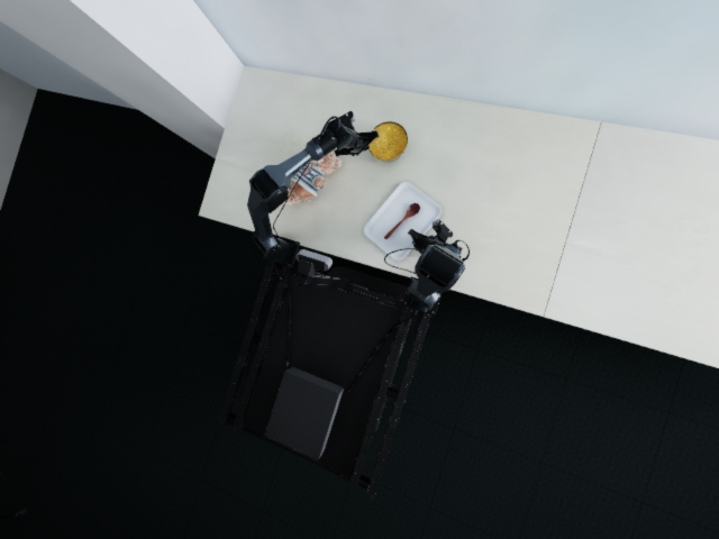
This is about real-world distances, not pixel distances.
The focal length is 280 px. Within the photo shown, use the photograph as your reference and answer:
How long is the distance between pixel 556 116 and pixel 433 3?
1.962 feet

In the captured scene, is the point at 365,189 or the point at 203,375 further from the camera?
the point at 203,375

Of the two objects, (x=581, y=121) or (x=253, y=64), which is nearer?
(x=581, y=121)

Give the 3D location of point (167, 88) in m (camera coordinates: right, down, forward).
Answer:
(-0.712, -0.675, 1.059)

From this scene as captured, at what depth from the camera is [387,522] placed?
176.6 cm

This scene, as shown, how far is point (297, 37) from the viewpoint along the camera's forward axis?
1038 millimetres

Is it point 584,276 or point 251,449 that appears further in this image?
point 251,449

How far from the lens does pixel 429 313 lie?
3.423 feet

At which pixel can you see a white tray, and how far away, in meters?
(388, 220), 1.121 meters

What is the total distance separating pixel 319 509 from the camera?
6.080ft

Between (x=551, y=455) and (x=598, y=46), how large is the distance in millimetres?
1913

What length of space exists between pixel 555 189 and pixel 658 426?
1534mm

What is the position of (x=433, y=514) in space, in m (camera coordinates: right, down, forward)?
(0.444, 1.480, 1.718)

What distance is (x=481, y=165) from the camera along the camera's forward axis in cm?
107.0

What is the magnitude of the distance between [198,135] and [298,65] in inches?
27.64

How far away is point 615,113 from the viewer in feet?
3.13

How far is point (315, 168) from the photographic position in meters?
1.12

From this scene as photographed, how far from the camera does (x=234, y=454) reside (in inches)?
78.50
